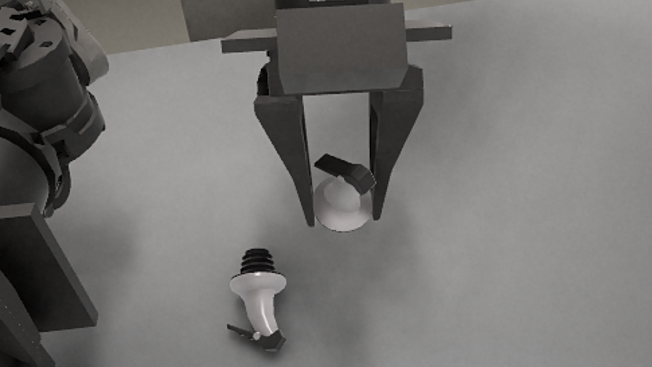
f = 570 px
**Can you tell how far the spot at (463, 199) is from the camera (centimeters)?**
41.6

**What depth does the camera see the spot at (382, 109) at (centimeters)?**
26.5

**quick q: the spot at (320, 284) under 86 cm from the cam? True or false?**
True

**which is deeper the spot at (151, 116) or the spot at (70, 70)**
spot at (151, 116)

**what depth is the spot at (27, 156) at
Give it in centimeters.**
24.1

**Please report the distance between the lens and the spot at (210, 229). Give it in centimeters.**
40.6

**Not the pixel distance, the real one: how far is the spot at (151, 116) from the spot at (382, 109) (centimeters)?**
30.2

